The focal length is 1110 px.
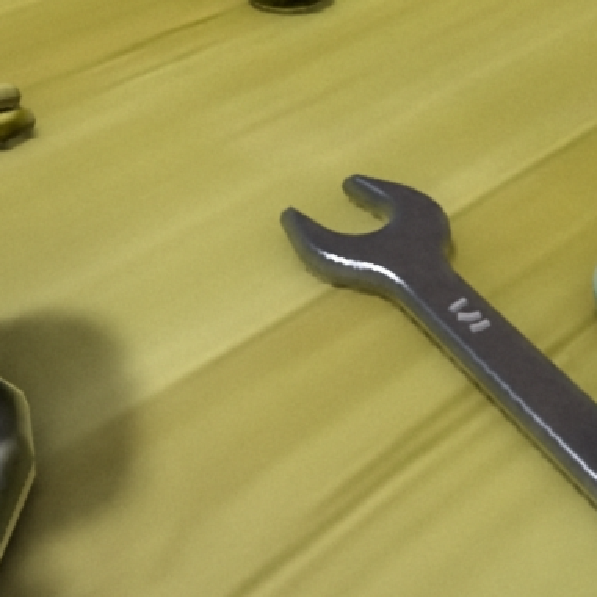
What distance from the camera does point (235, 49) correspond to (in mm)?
285

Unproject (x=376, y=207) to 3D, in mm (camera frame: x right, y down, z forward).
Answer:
(16, -18, 225)

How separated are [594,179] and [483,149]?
0.025 m

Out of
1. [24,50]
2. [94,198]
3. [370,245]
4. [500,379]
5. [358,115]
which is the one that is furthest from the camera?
[24,50]

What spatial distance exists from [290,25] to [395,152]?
0.067 m

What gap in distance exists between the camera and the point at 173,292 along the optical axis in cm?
20.7

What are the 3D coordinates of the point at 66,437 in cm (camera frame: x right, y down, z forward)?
(-3.7, 2.2, 17.8)

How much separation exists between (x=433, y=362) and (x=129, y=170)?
86 mm

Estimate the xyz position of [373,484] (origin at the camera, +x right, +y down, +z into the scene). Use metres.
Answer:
(0.012, 0.029, 0.170)

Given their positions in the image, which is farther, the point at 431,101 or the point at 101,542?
the point at 431,101

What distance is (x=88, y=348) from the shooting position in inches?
7.67

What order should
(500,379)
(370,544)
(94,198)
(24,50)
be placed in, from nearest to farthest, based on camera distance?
1. (370,544)
2. (500,379)
3. (94,198)
4. (24,50)

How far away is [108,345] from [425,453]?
59mm

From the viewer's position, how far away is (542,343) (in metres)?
0.196

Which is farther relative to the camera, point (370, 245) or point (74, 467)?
point (370, 245)

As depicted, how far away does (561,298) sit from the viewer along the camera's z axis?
206 mm

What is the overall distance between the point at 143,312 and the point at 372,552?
6.7cm

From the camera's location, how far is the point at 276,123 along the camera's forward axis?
256 millimetres

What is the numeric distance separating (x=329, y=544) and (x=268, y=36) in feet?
0.547

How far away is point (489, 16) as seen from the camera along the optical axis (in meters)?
0.302

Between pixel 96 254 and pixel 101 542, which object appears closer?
pixel 101 542

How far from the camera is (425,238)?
0.693 feet

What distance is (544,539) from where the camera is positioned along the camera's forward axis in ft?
0.529
